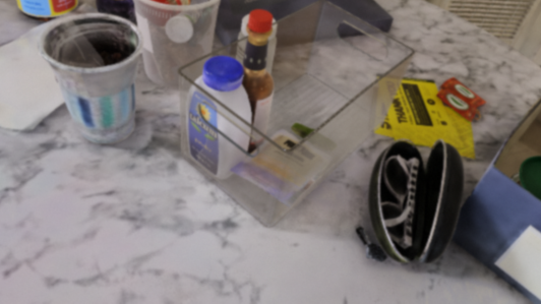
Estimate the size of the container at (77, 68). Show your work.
Actual size ≈ 14.2 cm
Edges: (74, 15), (134, 126)
Size in the image = √((134 - 74)² + (126 - 15)²) = 126 px
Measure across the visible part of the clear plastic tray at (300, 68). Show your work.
Actual size ≈ 28.3 cm
Edges: (200, 172), (362, 20)
Size in the image = √((362 - 200)² + (172 - 20)²) = 222 px
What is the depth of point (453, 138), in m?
0.647
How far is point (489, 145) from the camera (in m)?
0.655
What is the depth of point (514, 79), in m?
0.798
